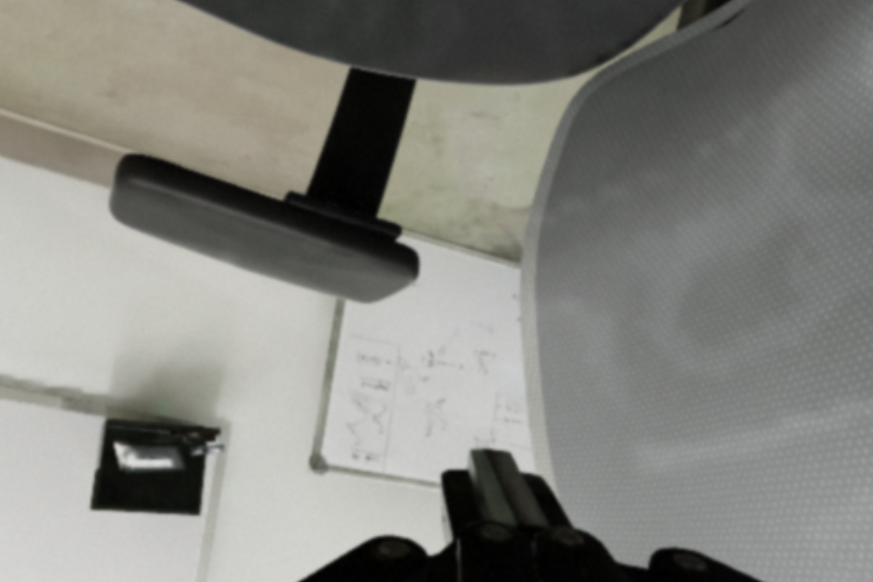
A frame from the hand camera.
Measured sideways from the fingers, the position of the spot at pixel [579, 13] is 4.6 inches right.
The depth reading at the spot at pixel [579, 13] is 18.6 inches.
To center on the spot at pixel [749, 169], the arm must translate right.
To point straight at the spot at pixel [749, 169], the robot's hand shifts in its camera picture up.
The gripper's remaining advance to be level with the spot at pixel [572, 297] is 11.7 inches.
